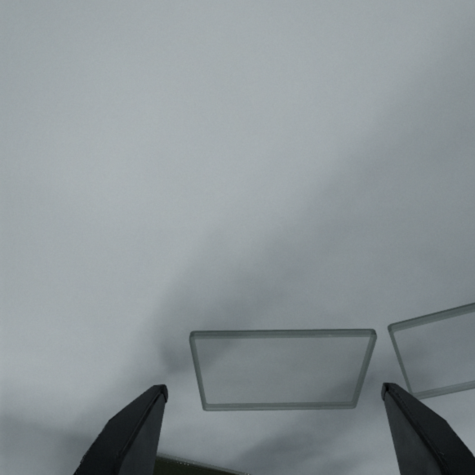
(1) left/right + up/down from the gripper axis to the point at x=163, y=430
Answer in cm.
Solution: left: 4 cm / down: 4 cm
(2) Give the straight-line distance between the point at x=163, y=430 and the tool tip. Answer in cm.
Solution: approx. 6 cm
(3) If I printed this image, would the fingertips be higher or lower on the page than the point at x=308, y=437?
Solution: higher
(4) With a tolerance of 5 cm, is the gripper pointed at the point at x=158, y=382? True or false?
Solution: true
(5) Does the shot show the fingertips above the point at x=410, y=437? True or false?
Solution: true
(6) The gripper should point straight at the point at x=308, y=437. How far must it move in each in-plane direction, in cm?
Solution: right: 1 cm / down: 4 cm
